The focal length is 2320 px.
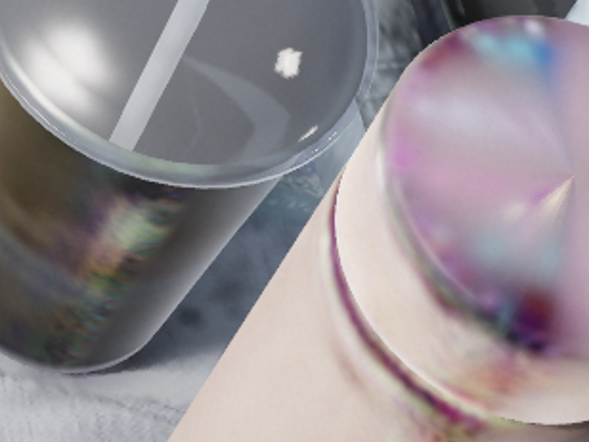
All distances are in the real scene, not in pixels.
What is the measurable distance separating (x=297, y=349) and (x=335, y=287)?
0.02 meters

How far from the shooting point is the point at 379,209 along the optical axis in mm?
371

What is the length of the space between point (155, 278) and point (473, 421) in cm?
16.4

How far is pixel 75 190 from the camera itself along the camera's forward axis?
19.58 inches

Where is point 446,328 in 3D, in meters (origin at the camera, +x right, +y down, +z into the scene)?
(0.024, 0.017, 0.368)

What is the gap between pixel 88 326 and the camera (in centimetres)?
55.6

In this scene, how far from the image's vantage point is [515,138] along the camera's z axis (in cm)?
37.8

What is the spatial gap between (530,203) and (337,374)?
0.05 m

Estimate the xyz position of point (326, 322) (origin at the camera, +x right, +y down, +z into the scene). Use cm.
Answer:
(0.5, 1.7, 39.4)

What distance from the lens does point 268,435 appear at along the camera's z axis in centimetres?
42.4

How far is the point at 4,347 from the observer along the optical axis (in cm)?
57.7

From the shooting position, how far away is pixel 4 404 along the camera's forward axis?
0.58m

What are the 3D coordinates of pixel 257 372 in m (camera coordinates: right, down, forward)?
(-0.007, 0.028, 0.425)

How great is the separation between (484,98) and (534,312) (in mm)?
39

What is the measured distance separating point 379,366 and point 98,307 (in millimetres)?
171

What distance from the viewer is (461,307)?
36.2cm

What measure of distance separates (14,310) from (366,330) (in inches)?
7.49

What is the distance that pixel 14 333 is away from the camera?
56.8 cm
